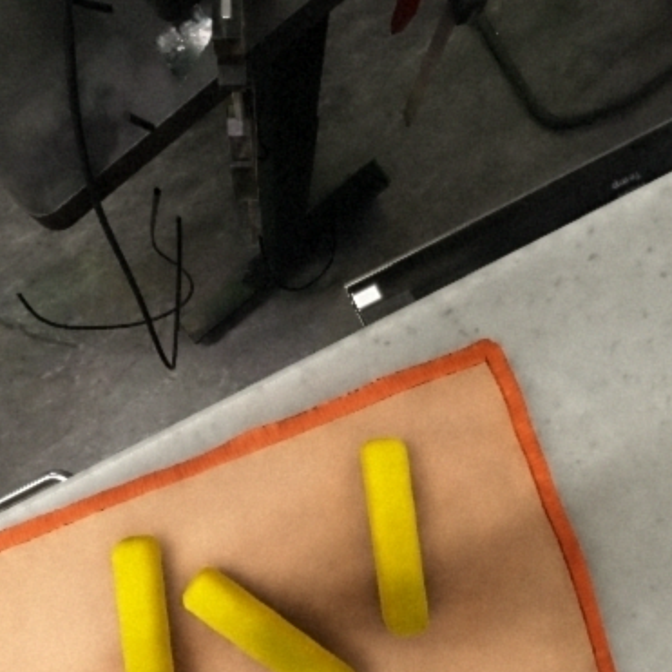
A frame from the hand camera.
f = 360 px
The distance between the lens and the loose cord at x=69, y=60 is 212mm.
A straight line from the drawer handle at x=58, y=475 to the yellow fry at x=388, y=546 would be 201mm long.
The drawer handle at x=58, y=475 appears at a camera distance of 177mm.
